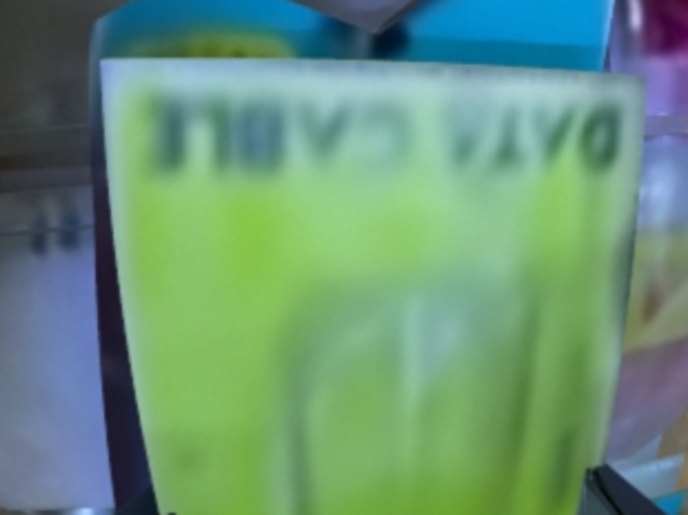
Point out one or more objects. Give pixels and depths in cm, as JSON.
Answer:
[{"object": "green data cable pack", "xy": [442, 391], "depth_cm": 10.6}]

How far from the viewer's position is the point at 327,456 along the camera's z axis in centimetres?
10.6

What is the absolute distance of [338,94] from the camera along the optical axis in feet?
0.292

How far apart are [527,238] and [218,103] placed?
49mm

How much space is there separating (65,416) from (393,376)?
0.087 meters

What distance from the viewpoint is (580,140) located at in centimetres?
9.7

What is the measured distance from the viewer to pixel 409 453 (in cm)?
10.9

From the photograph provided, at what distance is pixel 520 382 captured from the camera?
0.109 metres

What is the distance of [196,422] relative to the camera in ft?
0.330

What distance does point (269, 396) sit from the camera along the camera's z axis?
101mm

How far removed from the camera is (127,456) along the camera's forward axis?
13.8 centimetres

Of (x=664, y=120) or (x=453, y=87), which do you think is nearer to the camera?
(x=453, y=87)

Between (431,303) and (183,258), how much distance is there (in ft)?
0.119

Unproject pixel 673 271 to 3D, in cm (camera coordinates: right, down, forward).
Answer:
(8.2, 0.5, 15.9)

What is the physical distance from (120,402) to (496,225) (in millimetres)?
83

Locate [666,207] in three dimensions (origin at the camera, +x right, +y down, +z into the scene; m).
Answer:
(0.077, -0.011, 0.152)
